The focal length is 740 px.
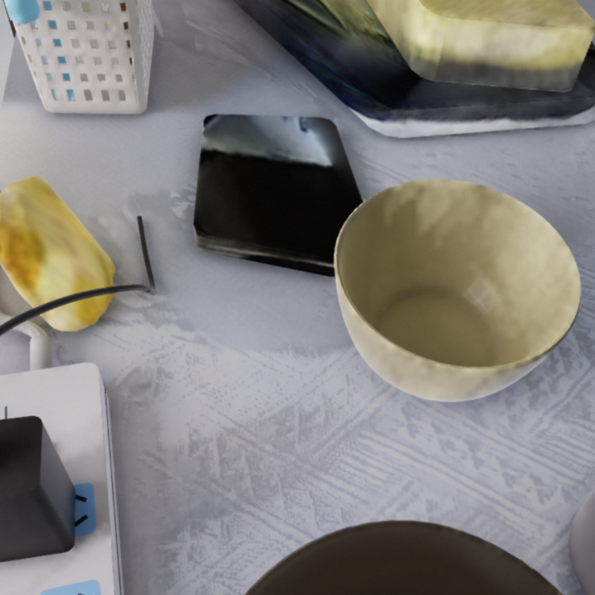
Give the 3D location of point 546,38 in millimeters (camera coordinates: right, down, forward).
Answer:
(160, -167, 476)

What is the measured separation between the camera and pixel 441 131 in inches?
20.09

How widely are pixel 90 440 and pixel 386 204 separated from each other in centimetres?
18.5

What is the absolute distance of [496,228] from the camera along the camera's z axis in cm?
39.6

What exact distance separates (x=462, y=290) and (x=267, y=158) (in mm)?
149

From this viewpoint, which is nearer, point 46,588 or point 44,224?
point 46,588

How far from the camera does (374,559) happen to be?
0.818 feet

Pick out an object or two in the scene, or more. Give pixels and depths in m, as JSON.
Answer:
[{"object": "yellow tissue pack", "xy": [490, 31], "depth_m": 0.475}, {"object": "pale yellow bowl", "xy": [499, 291], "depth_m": 0.407}, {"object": "white basket", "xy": [93, 96], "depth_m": 0.498}, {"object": "black flat case", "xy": [261, 166], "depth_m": 0.466}]

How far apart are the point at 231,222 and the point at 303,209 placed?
0.143 ft

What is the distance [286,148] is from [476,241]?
0.142 metres

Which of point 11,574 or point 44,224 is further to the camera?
point 44,224

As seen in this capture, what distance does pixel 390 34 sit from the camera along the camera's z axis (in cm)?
53.3

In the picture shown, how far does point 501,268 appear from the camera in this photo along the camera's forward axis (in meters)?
0.404

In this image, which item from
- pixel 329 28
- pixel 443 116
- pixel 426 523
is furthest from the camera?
pixel 329 28

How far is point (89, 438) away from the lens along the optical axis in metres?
0.336

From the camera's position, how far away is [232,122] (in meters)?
0.491

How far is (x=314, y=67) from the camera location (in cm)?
54.1

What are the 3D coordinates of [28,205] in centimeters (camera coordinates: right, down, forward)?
(-12.9, -4.4, 36.6)
